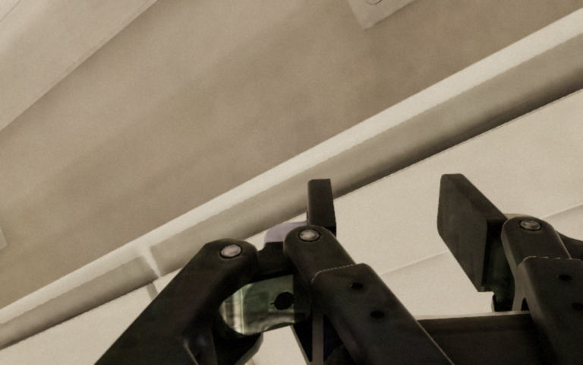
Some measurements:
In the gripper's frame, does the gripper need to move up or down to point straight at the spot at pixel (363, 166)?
Down
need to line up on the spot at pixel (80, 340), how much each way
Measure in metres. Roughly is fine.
Left by 0.23 m, then down by 0.26 m
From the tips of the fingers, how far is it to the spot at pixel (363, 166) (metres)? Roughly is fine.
0.19 m
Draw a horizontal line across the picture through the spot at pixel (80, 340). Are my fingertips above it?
Yes
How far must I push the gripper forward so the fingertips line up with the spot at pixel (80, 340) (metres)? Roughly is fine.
0.25 m
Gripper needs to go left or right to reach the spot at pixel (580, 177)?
Right
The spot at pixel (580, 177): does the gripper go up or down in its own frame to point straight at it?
Down
